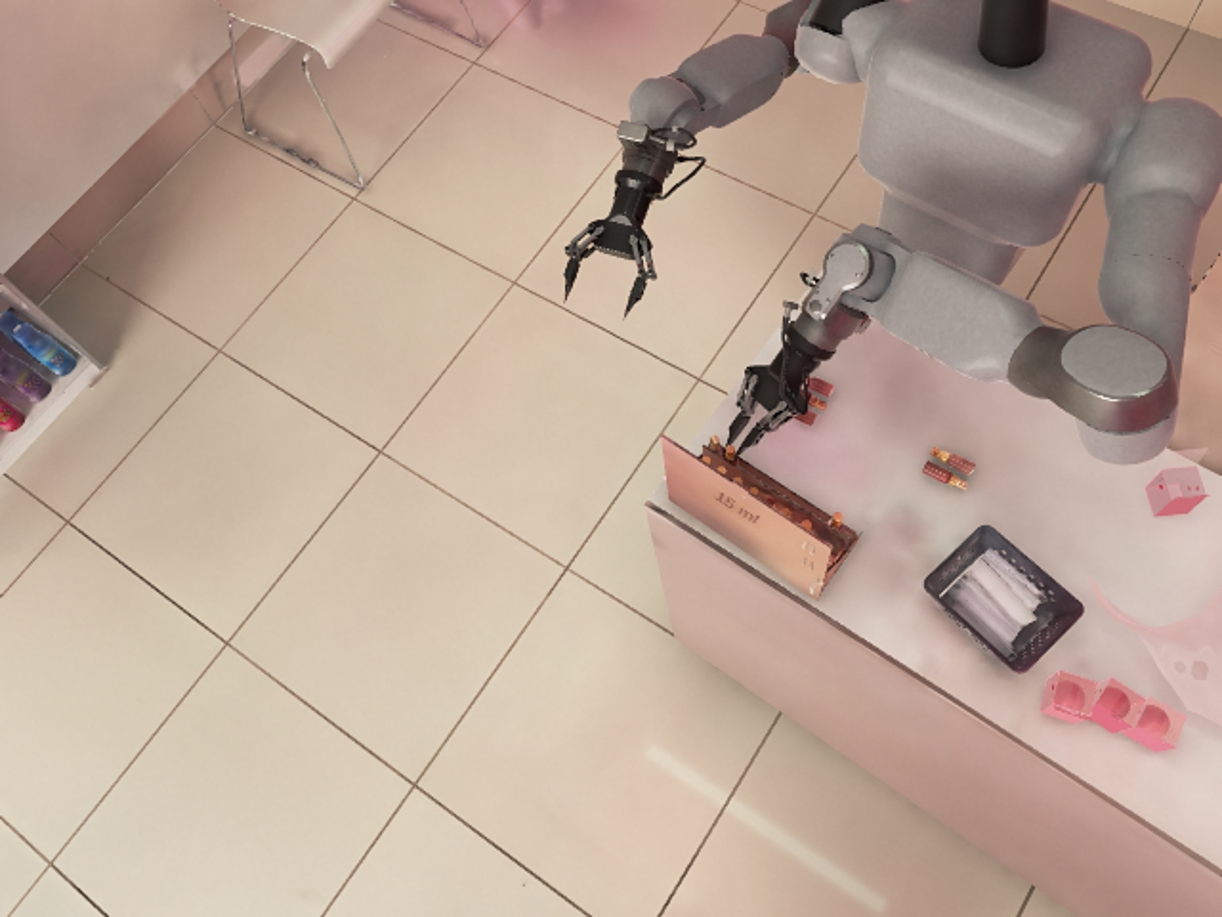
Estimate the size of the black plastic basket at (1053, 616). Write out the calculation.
True span ≈ 15.9 cm
Edges: (954, 550), (1051, 647)
Span in the image = √((1051 - 954)² + (647 - 550)²) = 137 px
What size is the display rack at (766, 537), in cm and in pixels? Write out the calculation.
True span ≈ 27.5 cm
Edges: (662, 450), (839, 566)
Span in the image = √((839 - 662)² + (566 - 450)²) = 212 px
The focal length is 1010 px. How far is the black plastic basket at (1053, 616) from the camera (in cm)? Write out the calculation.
Depth = focal length × true span / span in the image = 1010 × 15.9 / 137 = 117.2 cm
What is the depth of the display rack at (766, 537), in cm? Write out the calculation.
Depth = focal length × true span / span in the image = 1010 × 27.5 / 212 = 131.0 cm
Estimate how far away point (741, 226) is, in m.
2.517
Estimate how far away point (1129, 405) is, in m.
0.928
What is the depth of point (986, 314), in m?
1.064
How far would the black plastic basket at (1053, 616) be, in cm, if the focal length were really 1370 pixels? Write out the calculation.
Depth = focal length × true span / span in the image = 1370 × 15.9 / 137 = 159.0 cm
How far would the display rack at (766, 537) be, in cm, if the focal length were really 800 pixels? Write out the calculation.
Depth = focal length × true span / span in the image = 800 × 27.5 / 212 = 103.8 cm
